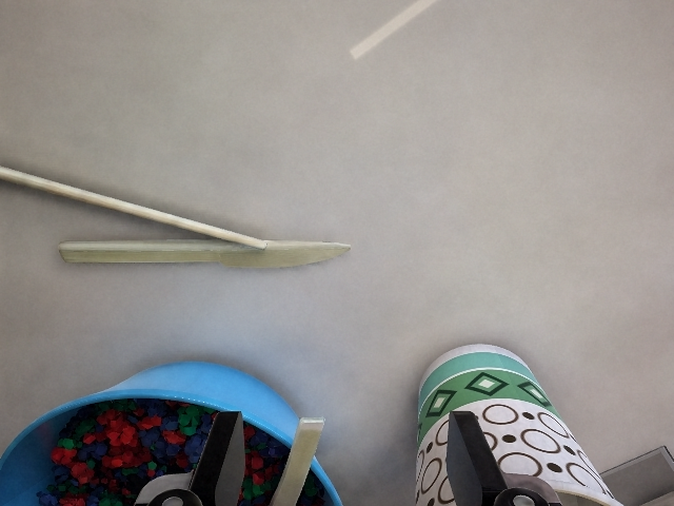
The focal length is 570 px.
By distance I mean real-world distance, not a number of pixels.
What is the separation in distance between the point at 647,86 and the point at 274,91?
0.529 feet

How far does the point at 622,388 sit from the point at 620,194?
0.11 meters

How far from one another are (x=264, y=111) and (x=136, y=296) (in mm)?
120

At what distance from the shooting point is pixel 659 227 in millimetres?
270

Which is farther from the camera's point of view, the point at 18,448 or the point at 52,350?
the point at 52,350

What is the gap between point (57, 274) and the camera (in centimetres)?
29.7

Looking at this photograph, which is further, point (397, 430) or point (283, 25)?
point (397, 430)

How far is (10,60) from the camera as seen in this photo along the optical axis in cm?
25.7

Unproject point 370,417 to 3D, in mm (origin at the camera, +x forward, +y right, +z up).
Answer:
(321, 19, -92)

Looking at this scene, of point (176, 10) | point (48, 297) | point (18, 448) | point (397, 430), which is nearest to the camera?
point (176, 10)

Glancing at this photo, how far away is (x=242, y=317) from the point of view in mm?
301

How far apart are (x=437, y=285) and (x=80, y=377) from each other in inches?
8.05

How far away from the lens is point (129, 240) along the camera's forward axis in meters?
0.29

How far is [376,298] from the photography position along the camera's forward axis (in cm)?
29.2

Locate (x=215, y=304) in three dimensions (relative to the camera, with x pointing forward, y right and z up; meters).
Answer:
(0.299, -0.063, -0.027)

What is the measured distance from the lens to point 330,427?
325 mm

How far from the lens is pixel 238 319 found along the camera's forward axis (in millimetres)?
302

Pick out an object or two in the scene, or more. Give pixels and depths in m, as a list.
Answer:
- blue bowl (27, 449): 0.275 m
- pale utensil (93, 250): 0.287 m
- long stick (101, 200): 0.273 m
